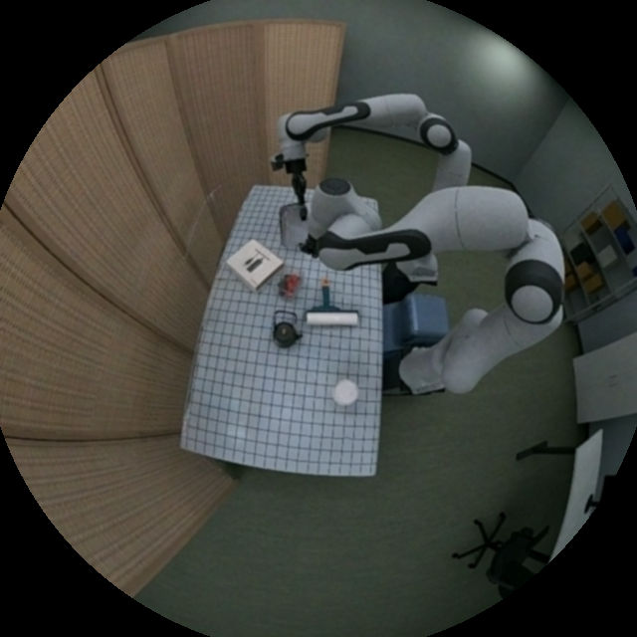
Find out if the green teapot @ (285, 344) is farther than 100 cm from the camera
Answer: no
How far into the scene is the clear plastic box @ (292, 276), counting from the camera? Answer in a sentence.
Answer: The image puts the clear plastic box @ (292, 276) at a depth of 86.6 cm.
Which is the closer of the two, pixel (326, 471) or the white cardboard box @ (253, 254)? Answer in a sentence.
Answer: Between pixel (326, 471) and the white cardboard box @ (253, 254), the one that comes first in depth is pixel (326, 471).
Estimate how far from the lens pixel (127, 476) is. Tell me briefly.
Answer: The range from the camera to pixel (127, 476) is 50.0 cm.
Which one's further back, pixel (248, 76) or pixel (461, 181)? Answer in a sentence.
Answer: Ranking pixel (248, 76) and pixel (461, 181) by depth, the farther comes out as pixel (248, 76).
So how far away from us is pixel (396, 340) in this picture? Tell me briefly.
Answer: Measured from the camera, pixel (396, 340) is 104.0 cm away.
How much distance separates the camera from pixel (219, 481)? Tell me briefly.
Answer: In camera coordinates, pixel (219, 481) has a depth of 103.5 cm.
